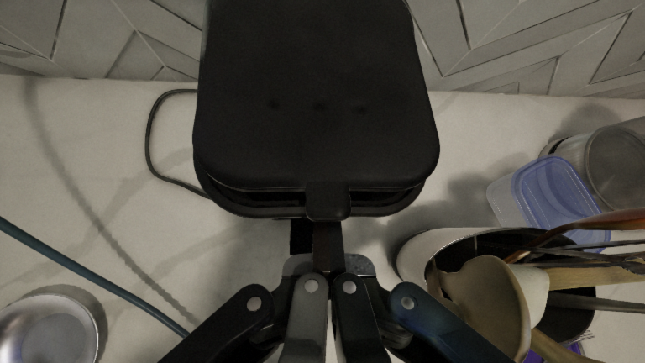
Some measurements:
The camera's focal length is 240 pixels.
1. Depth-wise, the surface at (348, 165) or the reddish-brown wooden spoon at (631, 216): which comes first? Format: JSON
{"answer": "surface at (348, 165)"}
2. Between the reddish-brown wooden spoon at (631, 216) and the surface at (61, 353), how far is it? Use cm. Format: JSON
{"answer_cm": 62.0}
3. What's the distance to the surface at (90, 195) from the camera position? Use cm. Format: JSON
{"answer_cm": 35.0}
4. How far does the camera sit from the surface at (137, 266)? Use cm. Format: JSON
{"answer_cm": 34.1}
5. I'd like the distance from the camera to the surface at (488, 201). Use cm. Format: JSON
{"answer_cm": 42.9}
